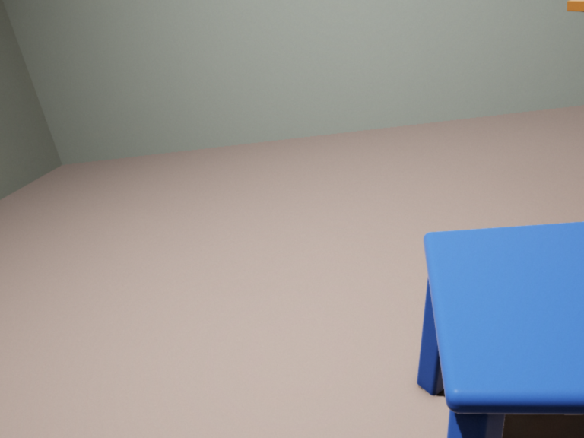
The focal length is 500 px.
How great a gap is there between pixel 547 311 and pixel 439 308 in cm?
9.8

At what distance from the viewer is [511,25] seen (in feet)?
6.360

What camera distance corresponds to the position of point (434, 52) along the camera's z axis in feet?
6.649

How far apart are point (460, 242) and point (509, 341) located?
7.58 inches

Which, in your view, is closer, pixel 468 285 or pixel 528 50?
pixel 468 285

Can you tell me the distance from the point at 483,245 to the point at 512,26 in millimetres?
1666

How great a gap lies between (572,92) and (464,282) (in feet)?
6.003

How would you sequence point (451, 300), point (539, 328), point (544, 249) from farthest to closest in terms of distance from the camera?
point (544, 249) → point (451, 300) → point (539, 328)

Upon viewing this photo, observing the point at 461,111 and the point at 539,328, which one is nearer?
the point at 539,328

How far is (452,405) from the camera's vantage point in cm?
40.5

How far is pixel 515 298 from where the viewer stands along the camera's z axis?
499 millimetres

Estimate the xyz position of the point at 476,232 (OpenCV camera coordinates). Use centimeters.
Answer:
(23.5, 1.7, 63.7)

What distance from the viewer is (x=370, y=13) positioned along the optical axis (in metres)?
2.005

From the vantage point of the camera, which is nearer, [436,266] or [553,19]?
[436,266]

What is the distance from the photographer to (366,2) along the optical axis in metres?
1.991

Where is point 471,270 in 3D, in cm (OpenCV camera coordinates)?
(20.1, 5.7, 55.9)

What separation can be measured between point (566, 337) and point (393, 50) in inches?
71.07

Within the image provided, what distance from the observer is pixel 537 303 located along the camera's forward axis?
0.486 metres

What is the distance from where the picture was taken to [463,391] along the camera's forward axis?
15.83 inches

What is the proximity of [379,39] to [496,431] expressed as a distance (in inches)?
73.41

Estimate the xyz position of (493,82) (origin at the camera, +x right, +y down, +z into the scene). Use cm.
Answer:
(82.2, -55.6, 203.6)

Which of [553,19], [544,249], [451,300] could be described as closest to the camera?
[451,300]

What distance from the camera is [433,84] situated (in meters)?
2.079
